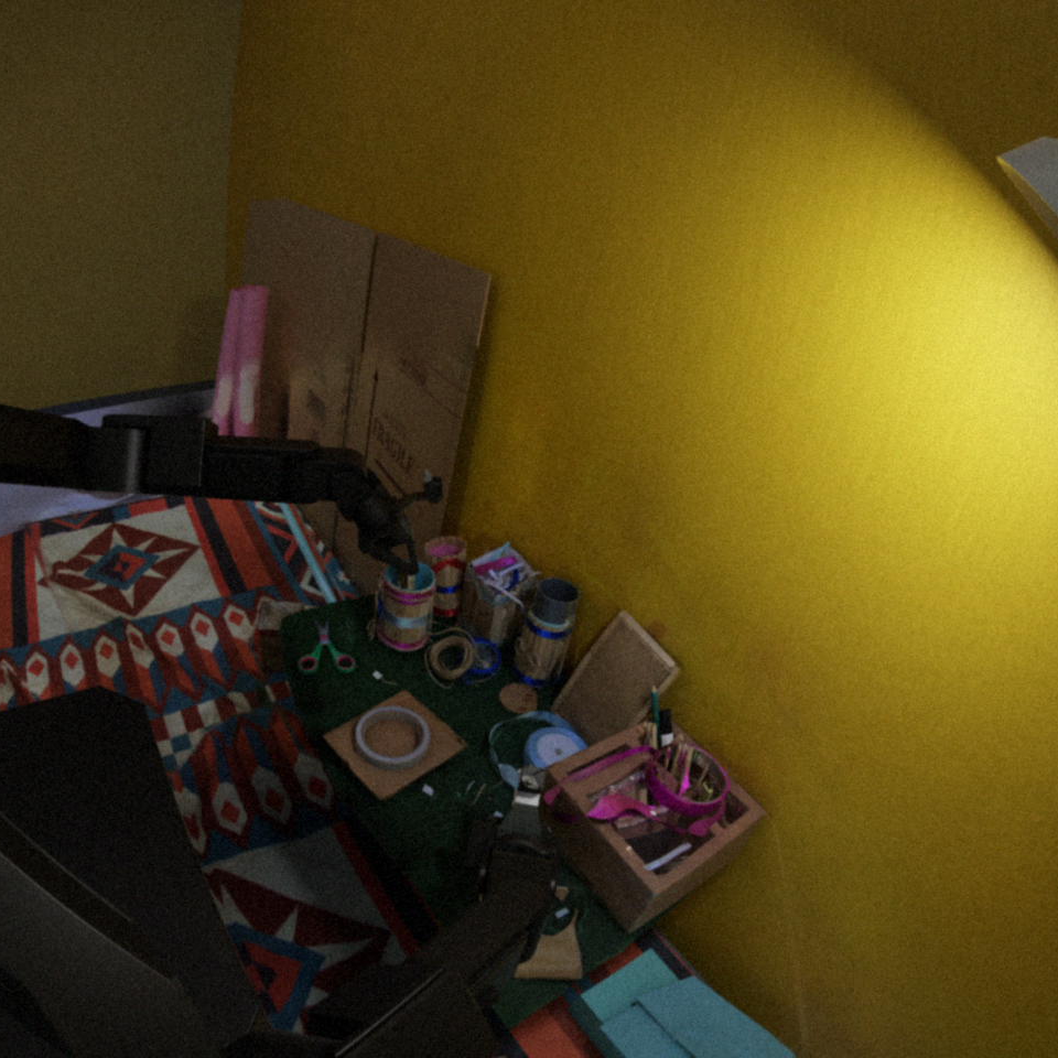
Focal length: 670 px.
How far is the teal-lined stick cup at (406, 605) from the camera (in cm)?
99.3
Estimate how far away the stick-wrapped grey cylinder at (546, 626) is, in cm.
100.5
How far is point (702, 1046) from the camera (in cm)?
67.4
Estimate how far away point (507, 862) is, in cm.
57.8
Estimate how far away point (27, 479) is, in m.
0.631
